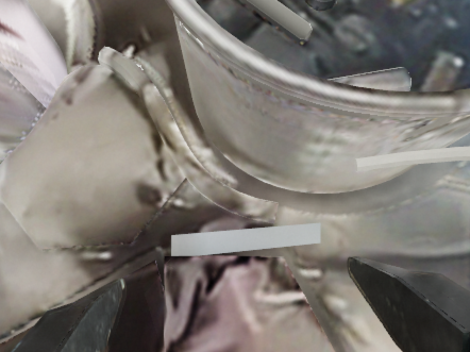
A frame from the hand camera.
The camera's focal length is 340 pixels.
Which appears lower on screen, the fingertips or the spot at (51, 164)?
the fingertips
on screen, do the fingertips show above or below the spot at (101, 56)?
below
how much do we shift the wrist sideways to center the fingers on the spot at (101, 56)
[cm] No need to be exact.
left 7 centimetres
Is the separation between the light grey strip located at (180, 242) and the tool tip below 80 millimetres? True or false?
true
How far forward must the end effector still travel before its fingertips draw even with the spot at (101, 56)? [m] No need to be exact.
~0.09 metres
